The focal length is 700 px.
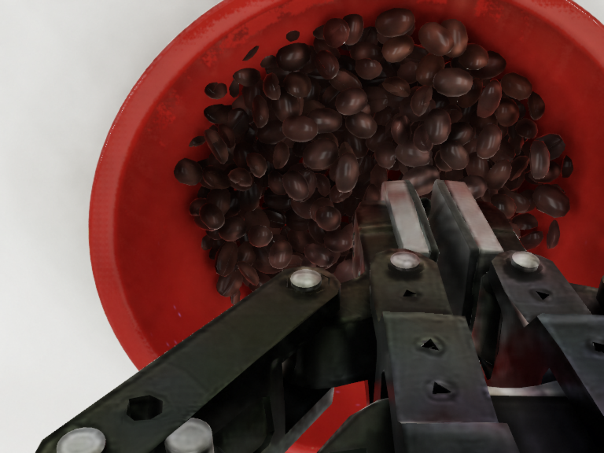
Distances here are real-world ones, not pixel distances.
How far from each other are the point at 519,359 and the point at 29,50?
18.1cm

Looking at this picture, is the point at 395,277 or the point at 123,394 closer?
the point at 123,394

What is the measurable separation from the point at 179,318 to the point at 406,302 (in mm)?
127

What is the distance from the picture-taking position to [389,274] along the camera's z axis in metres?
0.12

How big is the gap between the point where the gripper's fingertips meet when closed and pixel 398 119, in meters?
0.05

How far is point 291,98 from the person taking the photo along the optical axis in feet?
0.70

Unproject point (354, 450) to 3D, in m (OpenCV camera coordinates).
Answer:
(0.007, 0.028, 0.088)

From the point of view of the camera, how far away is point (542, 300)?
0.12 meters

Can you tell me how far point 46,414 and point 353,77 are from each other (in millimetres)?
192

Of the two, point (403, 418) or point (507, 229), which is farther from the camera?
point (507, 229)

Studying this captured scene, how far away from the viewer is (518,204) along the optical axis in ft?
0.74

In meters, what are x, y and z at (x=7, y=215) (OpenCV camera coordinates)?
(-0.105, -0.004, 0.250)

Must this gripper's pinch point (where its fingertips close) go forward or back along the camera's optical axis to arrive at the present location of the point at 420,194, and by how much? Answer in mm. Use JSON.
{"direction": "forward", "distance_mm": 47}

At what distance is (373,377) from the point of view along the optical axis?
0.414 ft

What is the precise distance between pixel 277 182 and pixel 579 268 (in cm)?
10.1

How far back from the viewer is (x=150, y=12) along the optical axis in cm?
21.8

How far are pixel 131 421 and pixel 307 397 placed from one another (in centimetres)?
4.2

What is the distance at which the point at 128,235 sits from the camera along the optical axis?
7.94 inches

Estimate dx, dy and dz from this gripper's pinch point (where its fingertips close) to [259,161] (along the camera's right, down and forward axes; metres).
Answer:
(-0.041, -0.018, 0.046)

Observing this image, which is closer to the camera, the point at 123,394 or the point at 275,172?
the point at 123,394

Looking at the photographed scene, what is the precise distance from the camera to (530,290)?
120 millimetres

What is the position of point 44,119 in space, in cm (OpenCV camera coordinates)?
(-8.6, -3.6, 23.3)

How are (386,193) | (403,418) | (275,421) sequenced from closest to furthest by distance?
(403,418), (275,421), (386,193)

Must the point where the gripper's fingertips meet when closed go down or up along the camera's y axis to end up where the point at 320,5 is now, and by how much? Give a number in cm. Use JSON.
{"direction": "up", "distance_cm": 5.8}

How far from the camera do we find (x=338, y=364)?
0.397 feet

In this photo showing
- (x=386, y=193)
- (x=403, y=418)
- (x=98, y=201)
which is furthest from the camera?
(x=98, y=201)

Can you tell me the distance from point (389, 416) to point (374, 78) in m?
0.14
